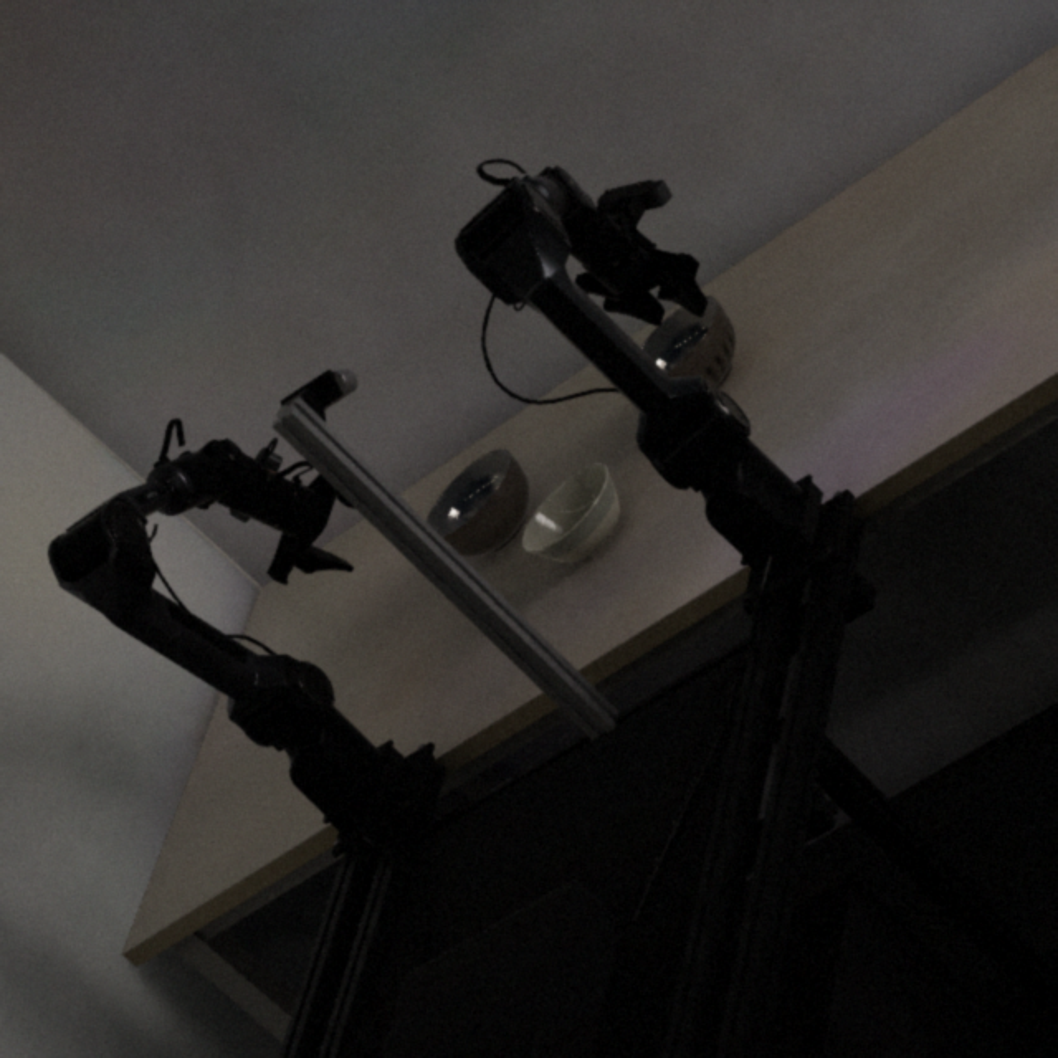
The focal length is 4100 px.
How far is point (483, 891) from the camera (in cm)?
422.0
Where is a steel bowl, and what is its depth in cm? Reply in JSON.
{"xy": [486, 488], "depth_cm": 488.8}
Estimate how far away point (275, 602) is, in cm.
527.2
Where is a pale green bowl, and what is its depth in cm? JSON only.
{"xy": [582, 501], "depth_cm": 467.6}
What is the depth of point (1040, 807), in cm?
508.1
